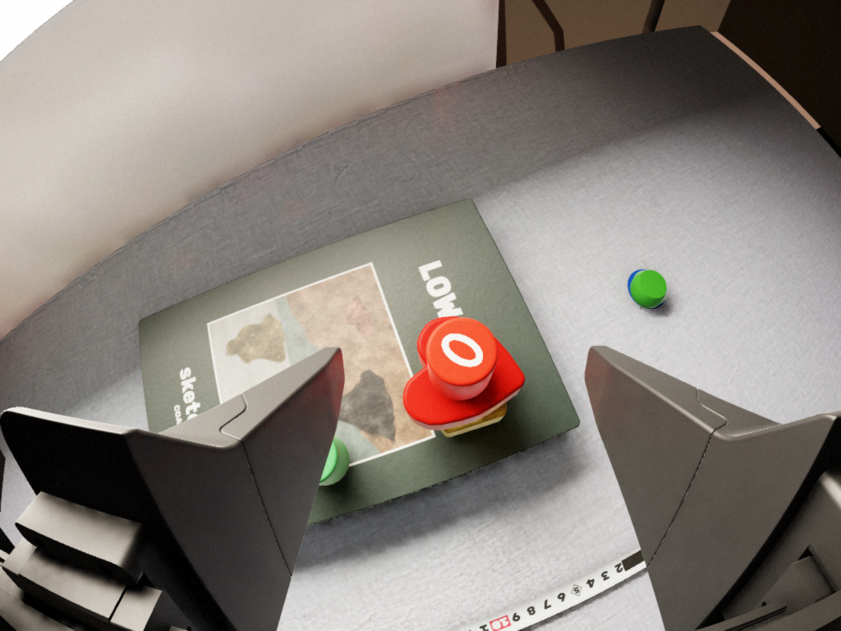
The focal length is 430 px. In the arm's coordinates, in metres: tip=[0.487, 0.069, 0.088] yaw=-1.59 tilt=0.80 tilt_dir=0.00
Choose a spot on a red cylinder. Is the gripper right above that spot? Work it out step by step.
Red cylinder: at (452, 342)
Where the gripper would land: (458, 416)
Gap right in the image ~ -0.003 m
Gap up in the image ~ 0.025 m
Image right, in the arm's axes = (cos(yaw), sin(yaw)) = (cos(-1.59), sin(-1.59)) = (-0.019, -1.000)
Image up, in the arm's axes = (-sin(yaw), cos(yaw)) = (1.000, -0.019)
Move = gap right * image right + gap up * image up = -0.003 * (-0.019, -1.000) + 0.025 * (1.000, -0.019) = (0.025, 0.003) m
Target = tip + move = (0.487, 0.069) + (0.025, 0.003) = (0.512, 0.072) m
Length of the move = sqrt(0.025**2 + 0.003**2) = 0.025 m
Lined up (within 0.02 m)? 0.025 >= 0.02, so no
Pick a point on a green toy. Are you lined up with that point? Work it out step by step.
Green toy: at (650, 288)
Where the gripper would land: (458, 416)
Gap right in the image ~ 0.136 m
Gap up in the image ~ 0.091 m
Image right, in the arm's axes = (cos(yaw), sin(yaw)) = (cos(-1.59), sin(-1.59)) = (-0.019, -1.000)
Image up, in the arm's axes = (-sin(yaw), cos(yaw)) = (1.000, -0.019)
Move = gap right * image right + gap up * image up = 0.136 * (-0.019, -1.000) + 0.091 * (1.000, -0.019) = (0.088, -0.138) m
Target = tip + move = (0.487, 0.069) + (0.088, -0.138) = (0.575, -0.069) m
Length of the move = sqrt(0.088**2 + (-0.138)**2) = 0.164 m
Lined up (within 0.02 m)? 0.164 >= 0.02, so no
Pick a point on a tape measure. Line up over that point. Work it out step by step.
Tape measure: at (592, 584)
Where the gripper would land: (458, 416)
Gap right in the image ~ 0.083 m
Gap up in the image ~ -0.097 m
Image right, in the arm's axes = (cos(yaw), sin(yaw)) = (cos(-1.59), sin(-1.59)) = (-0.019, -1.000)
Image up, in the arm's axes = (-sin(yaw), cos(yaw)) = (1.000, -0.019)
Move = gap right * image right + gap up * image up = 0.083 * (-0.019, -1.000) + (-0.097) * (1.000, -0.019) = (-0.099, -0.081) m
Target = tip + move = (0.487, 0.069) + (-0.099, -0.081) = (0.388, -0.012) m
Length of the move = sqrt((-0.099)**2 + (-0.081)**2) = 0.128 m
Lined up before moving (within 0.02 m)? 0.128 >= 0.02, so no
